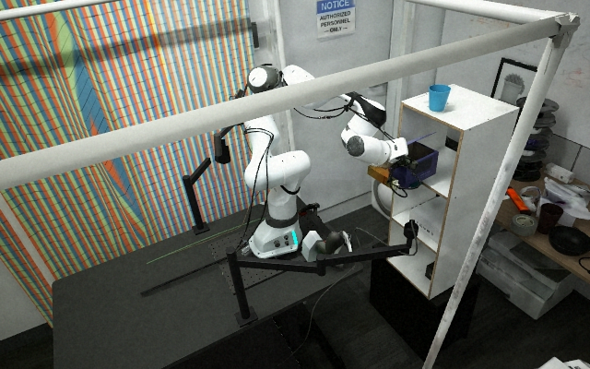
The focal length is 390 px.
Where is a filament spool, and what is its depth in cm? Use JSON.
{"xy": [540, 143], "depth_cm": 209.9}
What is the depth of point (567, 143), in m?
2.148
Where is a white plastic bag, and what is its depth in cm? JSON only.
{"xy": [570, 197], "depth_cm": 189.2}
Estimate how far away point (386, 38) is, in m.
2.642
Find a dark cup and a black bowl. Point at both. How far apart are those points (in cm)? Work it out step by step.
Dark cup: at (552, 213), depth ≈ 181.8 cm
Black bowl: at (580, 241), depth ≈ 175.2 cm
Gap in the image plane ≈ 14.6 cm
Depth gap = 181.8 − 175.2 = 6.6 cm
Total distance = √(gap in the image plane² + depth gap²) = √(14.6² + 6.6²) = 16.0 cm
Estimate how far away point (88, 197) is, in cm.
205.4
